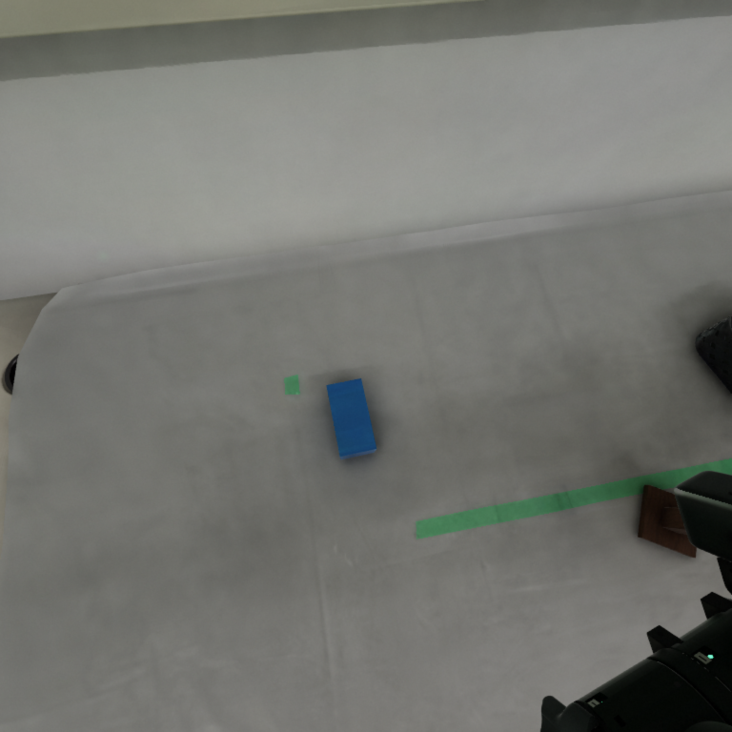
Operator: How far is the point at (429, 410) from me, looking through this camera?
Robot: 0.462 meters
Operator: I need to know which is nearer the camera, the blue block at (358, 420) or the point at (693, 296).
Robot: the blue block at (358, 420)
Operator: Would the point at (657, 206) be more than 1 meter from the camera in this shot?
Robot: no
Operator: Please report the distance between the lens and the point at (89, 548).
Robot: 0.399 meters
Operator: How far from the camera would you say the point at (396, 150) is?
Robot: 0.389 meters
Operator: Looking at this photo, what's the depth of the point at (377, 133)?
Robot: 0.367 meters
